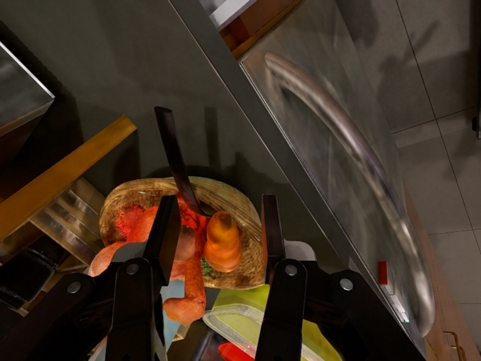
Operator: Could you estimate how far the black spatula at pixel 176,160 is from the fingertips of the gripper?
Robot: around 0.064 m
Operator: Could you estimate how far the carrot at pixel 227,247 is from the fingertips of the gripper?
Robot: around 0.079 m
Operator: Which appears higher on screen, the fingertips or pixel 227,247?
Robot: the fingertips
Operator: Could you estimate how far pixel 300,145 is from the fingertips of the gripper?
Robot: around 0.183 m
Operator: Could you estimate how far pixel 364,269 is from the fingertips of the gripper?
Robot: around 0.300 m
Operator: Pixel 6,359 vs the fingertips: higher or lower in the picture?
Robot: lower
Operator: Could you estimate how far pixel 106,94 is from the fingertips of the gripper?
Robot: around 0.207 m
